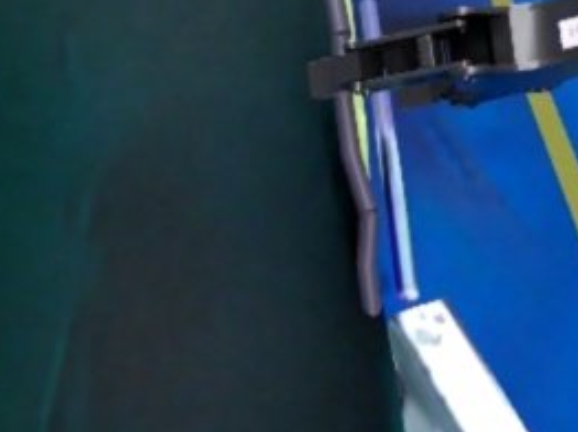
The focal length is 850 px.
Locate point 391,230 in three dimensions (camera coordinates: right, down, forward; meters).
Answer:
(0.055, 0.008, 0.455)

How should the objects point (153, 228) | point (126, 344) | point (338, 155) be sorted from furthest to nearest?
1. point (338, 155)
2. point (153, 228)
3. point (126, 344)

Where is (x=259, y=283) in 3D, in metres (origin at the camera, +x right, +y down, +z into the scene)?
(-0.014, 0.032, 0.406)

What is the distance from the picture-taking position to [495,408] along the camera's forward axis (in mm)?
374

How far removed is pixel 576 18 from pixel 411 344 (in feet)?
0.546

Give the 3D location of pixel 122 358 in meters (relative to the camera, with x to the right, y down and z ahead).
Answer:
(-0.072, 0.062, 0.374)

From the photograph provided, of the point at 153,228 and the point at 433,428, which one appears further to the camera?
the point at 153,228

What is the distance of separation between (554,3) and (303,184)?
178mm

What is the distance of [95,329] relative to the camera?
1.254 feet

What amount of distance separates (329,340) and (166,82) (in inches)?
7.46

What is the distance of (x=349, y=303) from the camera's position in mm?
402

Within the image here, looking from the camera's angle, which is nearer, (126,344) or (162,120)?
(126,344)

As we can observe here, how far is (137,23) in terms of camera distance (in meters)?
0.522

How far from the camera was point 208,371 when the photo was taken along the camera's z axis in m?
0.373

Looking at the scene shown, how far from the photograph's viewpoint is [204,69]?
0.501m

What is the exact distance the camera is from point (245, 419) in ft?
1.179

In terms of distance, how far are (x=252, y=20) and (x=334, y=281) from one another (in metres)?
0.202

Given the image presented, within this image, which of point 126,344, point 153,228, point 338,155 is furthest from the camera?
point 338,155

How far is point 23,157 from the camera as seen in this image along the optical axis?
44.4 centimetres

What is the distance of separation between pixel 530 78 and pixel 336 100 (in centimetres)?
10.2

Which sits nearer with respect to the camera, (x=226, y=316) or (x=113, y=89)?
(x=226, y=316)

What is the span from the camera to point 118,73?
491 millimetres
